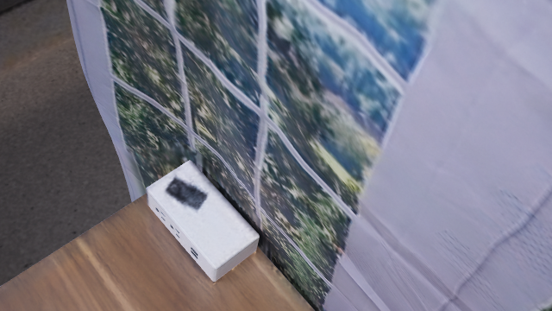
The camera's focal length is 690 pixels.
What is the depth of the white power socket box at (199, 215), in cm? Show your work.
Physical size: about 14.6 cm
Edge pixels: (165, 175), (239, 262)
Apparent size = sqrt((239 - 165)^2 + (262 - 175)^2) = 114 px
Depth = focal length * physical size / apparent size = 690 * 14.6 / 114 = 88.4 cm
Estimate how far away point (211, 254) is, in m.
0.828
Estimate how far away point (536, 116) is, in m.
0.355
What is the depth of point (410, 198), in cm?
49.5
